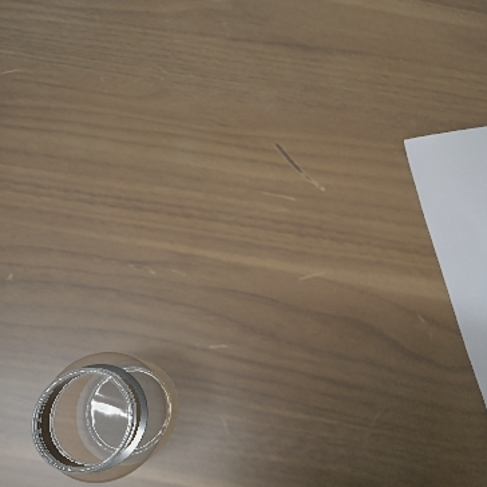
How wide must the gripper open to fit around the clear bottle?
A gripper closing on the clear bottle needs an opening of about 5.3 cm.

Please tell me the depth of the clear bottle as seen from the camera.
In this image, the depth of the clear bottle is roughly 16.9 cm.

